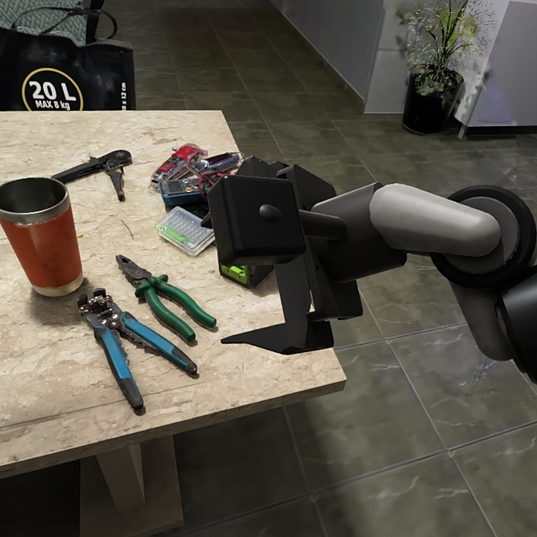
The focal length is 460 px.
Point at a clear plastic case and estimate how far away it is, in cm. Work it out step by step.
Position in the image: (196, 235)
Edges: (164, 216), (207, 245)
Span in pixels = √((207 − 164)² + (245 − 216)²) = 52 px
Real span ≈ 9.4 cm
Distance = focal length × real span / span in pixels = 460 × 9.4 / 52 = 83.2 cm
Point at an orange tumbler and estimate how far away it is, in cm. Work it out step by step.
Position in the image: (51, 248)
Edges: (19, 178), (75, 289)
Span in pixels = √((75 − 19)² + (289 − 178)²) = 124 px
Real span ≈ 16.8 cm
Distance = focal length × real span / span in pixels = 460 × 16.8 / 124 = 62.3 cm
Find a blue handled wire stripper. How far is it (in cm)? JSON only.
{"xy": [101, 305], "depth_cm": 64.3}
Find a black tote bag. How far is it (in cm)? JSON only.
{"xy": [23, 82], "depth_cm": 129.2}
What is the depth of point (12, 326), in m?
0.63
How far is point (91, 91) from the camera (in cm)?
134.2
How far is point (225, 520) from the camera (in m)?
1.14
